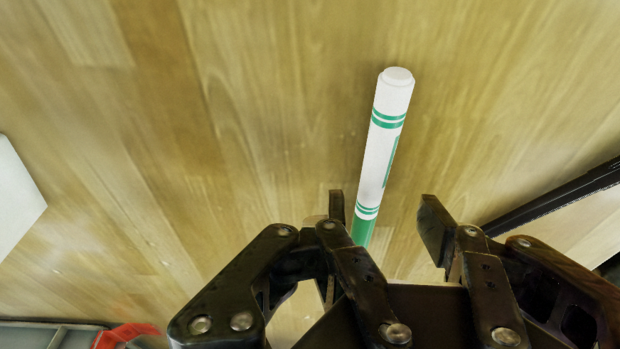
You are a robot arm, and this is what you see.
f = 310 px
Q1. From where this photo was taken, how far away is point column 172, row 137? No need to be exact. Say it as you would aloud.
A1. Seventeen centimetres.

Q2. Measure point column 579, row 249 to point column 234, row 209, straight line. No need to be exact. Say it as you would aloud.
A2. Twenty-five centimetres.

Q3. Which of point column 234, row 209 and point column 586, row 345 is the camera farther from?
A3. Point column 234, row 209.

Q4. I'd like the distance from the camera to point column 427, row 343. No need to be exact. Say it as you would aloud.
A4. Eight centimetres.

Q5. Point column 90, row 200 vs point column 196, row 271: is the first one farther from the camera?
A5. Nope.

Q6. please estimate depth for point column 579, row 249
No need to be exact. Say it as you would aloud.
A6. Twenty-two centimetres.

Q7. Tell me how far it is between point column 90, row 200 and point column 172, row 137. No need to be exact. Say it as you would aloud.
A7. Nine centimetres.

